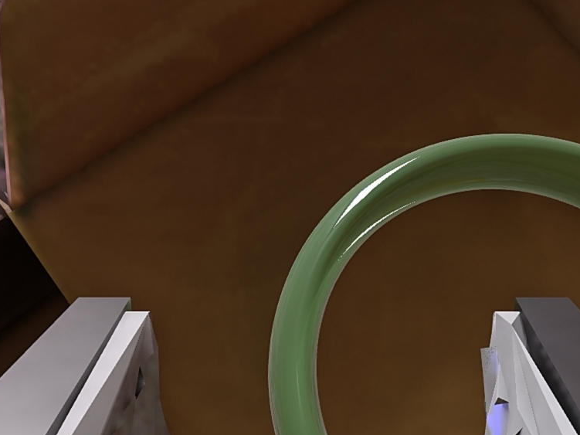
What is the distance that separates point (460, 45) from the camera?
14.9 centimetres

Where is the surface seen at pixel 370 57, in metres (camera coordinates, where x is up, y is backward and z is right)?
(0.029, -0.147, 0.015)

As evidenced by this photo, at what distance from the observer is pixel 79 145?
13.3 centimetres

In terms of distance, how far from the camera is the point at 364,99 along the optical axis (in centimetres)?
14.4

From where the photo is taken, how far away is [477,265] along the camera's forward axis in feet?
0.437

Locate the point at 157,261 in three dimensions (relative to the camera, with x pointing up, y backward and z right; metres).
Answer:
(-0.007, -0.131, -0.021)

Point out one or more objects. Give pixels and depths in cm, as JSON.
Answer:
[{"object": "green jade bangle", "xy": [349, 219], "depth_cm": 11.8}]

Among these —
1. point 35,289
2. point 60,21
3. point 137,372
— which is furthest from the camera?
point 35,289

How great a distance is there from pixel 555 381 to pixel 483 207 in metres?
0.085

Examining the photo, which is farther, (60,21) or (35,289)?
(35,289)

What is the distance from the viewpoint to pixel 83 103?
129 mm

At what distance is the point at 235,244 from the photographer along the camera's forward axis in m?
0.133

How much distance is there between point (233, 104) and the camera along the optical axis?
142mm

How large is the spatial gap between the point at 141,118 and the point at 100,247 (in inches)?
0.91

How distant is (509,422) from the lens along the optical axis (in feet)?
0.185

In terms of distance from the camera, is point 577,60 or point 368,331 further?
point 577,60

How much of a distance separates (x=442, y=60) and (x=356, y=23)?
0.68 inches

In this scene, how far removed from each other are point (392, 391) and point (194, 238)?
0.133ft
